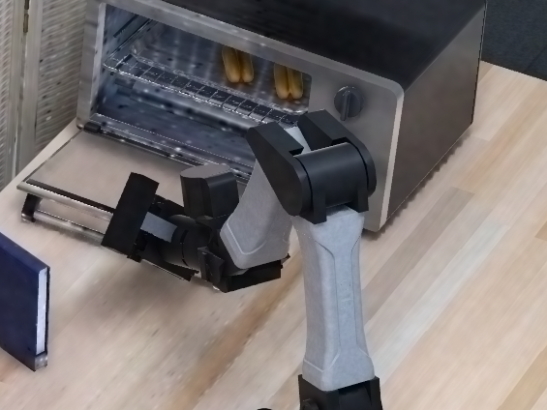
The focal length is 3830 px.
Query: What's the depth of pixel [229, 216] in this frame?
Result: about 421 centimeters
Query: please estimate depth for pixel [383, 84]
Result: about 451 centimeters
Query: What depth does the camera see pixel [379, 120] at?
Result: about 453 centimeters
